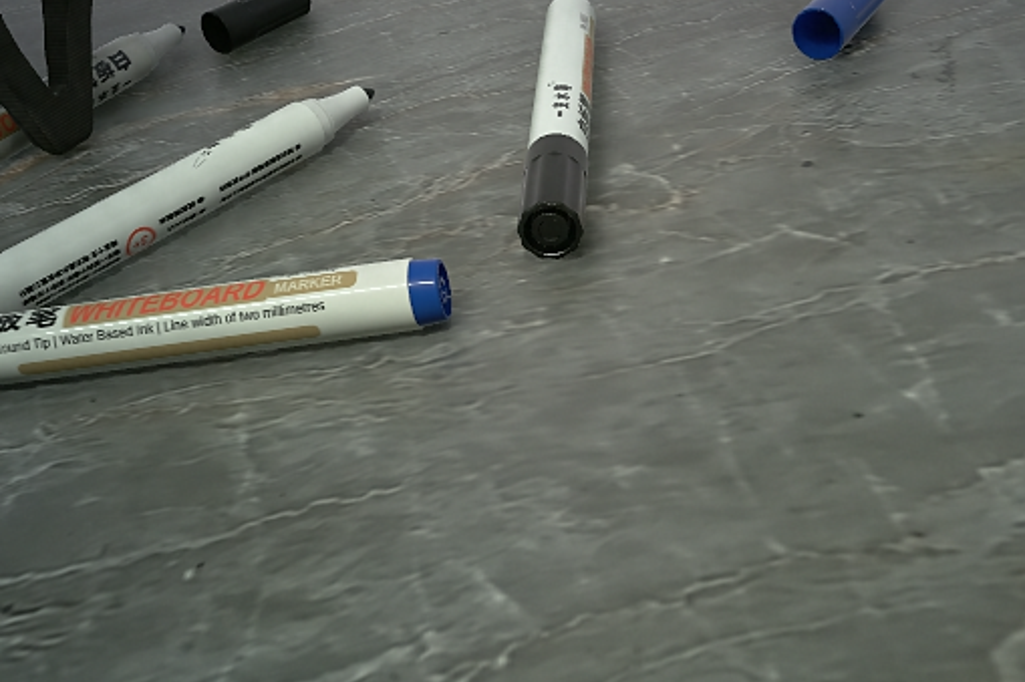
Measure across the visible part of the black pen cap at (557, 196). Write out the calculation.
Physical span: about 1.3 cm
Edge pixels: (521, 194), (585, 198)
Apparent span = sqrt((585 - 521)^2 + (198 - 194)^2) = 64 px
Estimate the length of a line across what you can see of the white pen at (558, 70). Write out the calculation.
Physical span: about 1.3 cm
Edge pixels: (539, 68), (591, 74)
Apparent span = sqrt((591 - 539)^2 + (74 - 68)^2) = 52 px
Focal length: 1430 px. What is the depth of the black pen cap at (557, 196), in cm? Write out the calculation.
Distance from the camera = focal length * physical span / apparent span = 1430 * 1.3 / 64 = 29.0 cm
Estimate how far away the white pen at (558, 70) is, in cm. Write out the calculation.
Distance from the camera = focal length * physical span / apparent span = 1430 * 1.3 / 52 = 35.8 cm
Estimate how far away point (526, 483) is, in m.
0.231
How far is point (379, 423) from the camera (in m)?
0.252
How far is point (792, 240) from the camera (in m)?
0.287
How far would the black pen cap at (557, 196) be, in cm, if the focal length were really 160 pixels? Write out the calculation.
Distance from the camera = focal length * physical span / apparent span = 160 * 1.3 / 64 = 3.2 cm
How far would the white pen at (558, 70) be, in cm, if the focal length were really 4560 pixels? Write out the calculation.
Distance from the camera = focal length * physical span / apparent span = 4560 * 1.3 / 52 = 114.0 cm
